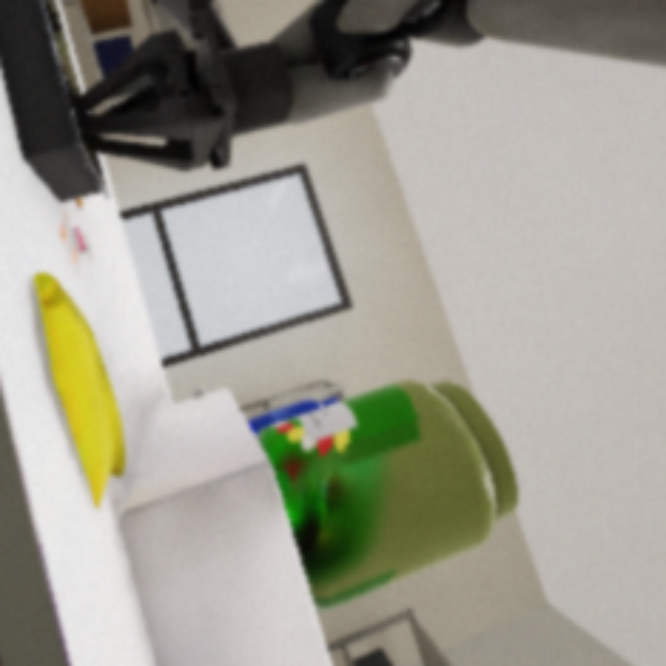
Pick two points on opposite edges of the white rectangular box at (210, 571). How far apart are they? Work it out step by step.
Actual size ≈ 8.4 cm
Opposite edges: (136, 594), (295, 547)
Apparent size = √((295 − 136)² + (594 − 547)²) = 166 px
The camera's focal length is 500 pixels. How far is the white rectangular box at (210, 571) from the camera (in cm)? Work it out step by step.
Distance = focal length × actual size ÷ apparent size = 500 × 8.4 ÷ 166 = 25.3 cm
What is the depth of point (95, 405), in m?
0.242
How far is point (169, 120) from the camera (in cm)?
30.4
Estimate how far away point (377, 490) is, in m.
0.301
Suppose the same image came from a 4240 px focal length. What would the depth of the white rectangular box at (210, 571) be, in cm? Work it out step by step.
Distance = focal length × actual size ÷ apparent size = 4240 × 8.4 ÷ 166 = 214.6 cm
